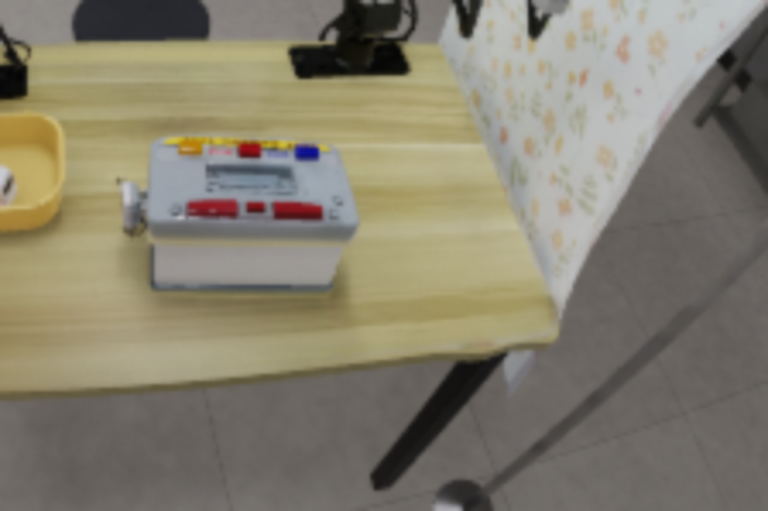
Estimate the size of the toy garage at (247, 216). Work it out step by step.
True size: about 23.3 cm
Edge pixels: (141, 216), (355, 216)
Size in the image = 355 - 141 = 214 px
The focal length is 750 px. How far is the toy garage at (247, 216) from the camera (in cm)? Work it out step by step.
Distance from the camera = focal length * true size / size in the image = 750 * 23.3 / 214 = 81.7 cm
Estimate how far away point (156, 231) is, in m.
0.78
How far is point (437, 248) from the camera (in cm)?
101.8
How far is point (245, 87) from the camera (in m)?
1.14
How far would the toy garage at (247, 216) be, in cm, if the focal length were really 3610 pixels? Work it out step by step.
Distance from the camera = focal length * true size / size in the image = 3610 * 23.3 / 214 = 393.1 cm
